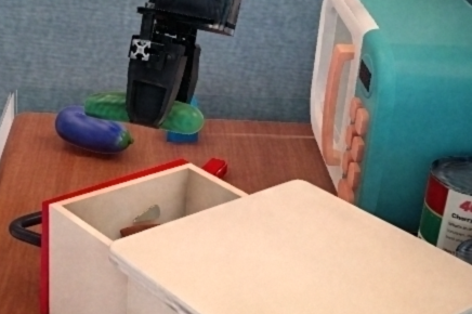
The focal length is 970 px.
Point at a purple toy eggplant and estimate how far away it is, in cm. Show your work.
Position in the image: (97, 133)
Edges: (57, 115), (126, 148)
Size in pixels = √((126 − 57)² + (148 − 115)²) = 76 px
Actual size ≈ 7.0 cm
Depth = focal length × actual size / size in pixels = 970 × 7.0 / 76 = 89.3 cm
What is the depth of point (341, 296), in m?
0.48
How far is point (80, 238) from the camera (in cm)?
57.7
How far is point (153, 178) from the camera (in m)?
0.64
